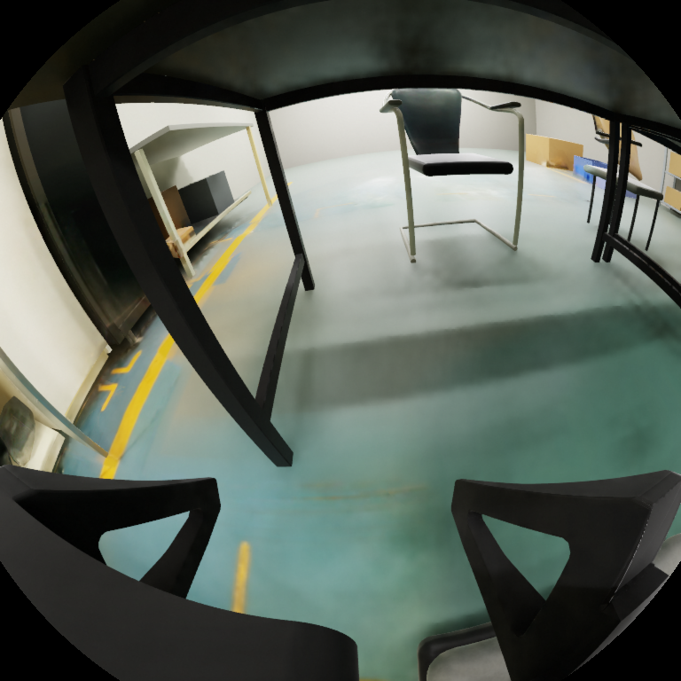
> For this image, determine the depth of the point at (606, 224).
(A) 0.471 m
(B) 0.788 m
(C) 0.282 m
B
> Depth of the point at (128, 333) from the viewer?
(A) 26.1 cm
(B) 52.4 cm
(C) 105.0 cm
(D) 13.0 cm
C
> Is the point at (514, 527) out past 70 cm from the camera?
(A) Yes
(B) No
B
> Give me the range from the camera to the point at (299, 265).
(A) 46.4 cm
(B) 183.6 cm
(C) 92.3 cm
C
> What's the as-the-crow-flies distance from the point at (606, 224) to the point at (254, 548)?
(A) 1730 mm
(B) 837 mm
A
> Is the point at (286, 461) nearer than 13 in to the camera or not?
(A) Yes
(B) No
B
